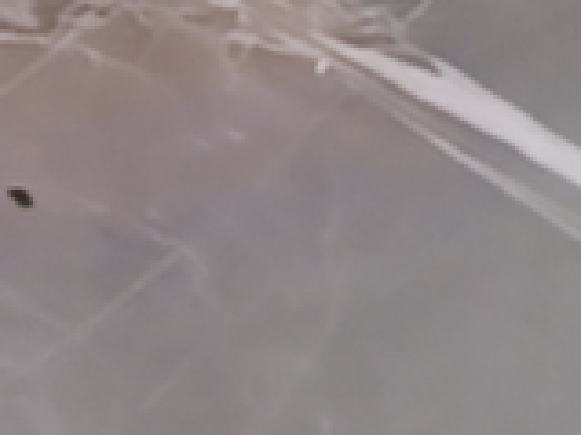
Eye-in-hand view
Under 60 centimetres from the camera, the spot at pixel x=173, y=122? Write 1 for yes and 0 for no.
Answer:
1
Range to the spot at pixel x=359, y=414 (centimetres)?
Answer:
25.0 centimetres.
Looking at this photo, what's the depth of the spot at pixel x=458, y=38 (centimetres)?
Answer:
26.5 centimetres.
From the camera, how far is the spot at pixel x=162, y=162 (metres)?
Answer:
0.262 metres.
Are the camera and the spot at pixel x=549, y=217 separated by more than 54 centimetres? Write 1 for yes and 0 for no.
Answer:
0
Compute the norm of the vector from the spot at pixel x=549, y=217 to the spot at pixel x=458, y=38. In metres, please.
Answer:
0.027 metres.
